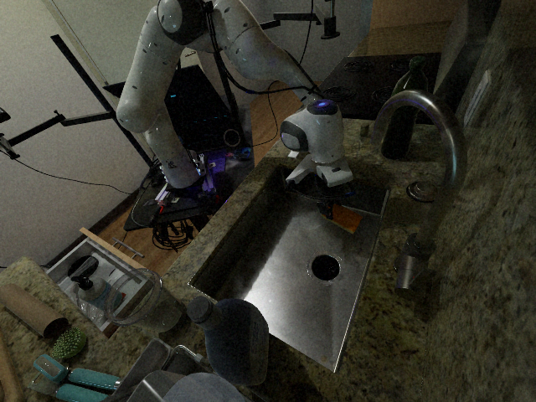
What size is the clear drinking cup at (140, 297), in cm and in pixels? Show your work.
Physical span ≈ 16.6 cm
Edges: (107, 292), (185, 306)
Span in the image = √((185 - 107)² + (306 - 292)²) = 79 px
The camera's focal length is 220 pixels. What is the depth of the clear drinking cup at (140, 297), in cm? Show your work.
Depth = focal length · physical span / span in the image = 220 · 16.6 / 79 = 46.2 cm
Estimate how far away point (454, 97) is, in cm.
74.4
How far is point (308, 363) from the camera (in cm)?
41.6
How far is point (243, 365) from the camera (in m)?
0.300
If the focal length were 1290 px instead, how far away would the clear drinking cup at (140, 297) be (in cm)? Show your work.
Depth = focal length · physical span / span in the image = 1290 · 16.6 / 79 = 271.1 cm
